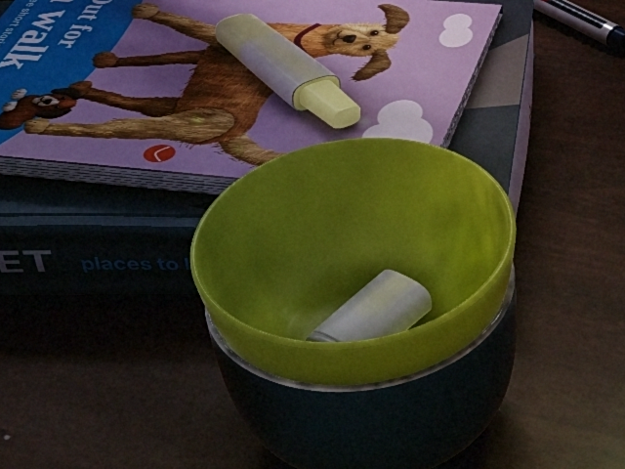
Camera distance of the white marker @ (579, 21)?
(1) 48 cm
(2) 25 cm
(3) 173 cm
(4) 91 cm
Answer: 4
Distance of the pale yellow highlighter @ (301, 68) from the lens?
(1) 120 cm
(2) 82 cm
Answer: 2
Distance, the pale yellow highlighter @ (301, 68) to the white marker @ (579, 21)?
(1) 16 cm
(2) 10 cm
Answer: 1
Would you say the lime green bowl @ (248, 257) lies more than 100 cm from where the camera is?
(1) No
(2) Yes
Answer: 1
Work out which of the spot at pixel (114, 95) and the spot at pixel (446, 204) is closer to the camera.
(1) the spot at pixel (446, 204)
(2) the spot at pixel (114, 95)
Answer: 1
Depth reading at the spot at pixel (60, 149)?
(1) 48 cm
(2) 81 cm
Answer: 2
